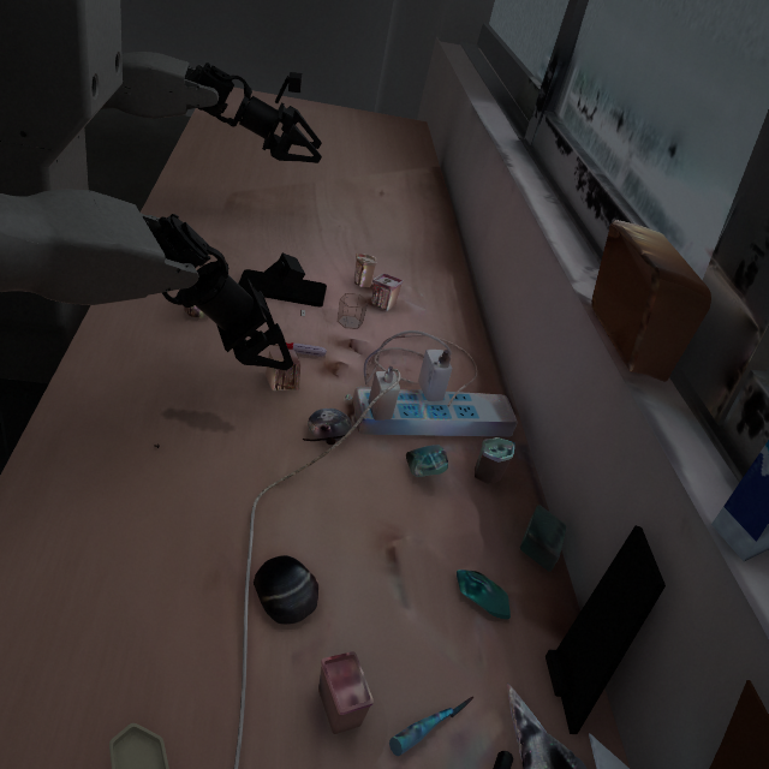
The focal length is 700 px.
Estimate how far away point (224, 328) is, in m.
0.91
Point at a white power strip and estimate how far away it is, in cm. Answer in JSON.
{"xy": [431, 421], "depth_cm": 97.1}
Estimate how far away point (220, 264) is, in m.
0.86
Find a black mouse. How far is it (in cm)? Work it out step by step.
Location: (287, 589)
Endpoints: (261, 565), (309, 613)
Size in the image = √((309 - 261)² + (613 - 565)²) = 68 px
Real size ≈ 7.4 cm
Distance from the camera = focal length × real size / size in the image = 700 × 7.4 / 68 = 76.2 cm
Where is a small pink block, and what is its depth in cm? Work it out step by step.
Location: (344, 684)
Endpoints: (332, 656), (356, 727)
Size in the image = √((356 - 332)² + (727 - 656)²) = 75 px
Real size ≈ 6.7 cm
Distance from the camera = focal length × real size / size in the image = 700 × 6.7 / 75 = 62.5 cm
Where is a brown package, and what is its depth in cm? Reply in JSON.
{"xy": [639, 302], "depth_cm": 83.3}
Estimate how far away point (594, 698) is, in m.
0.66
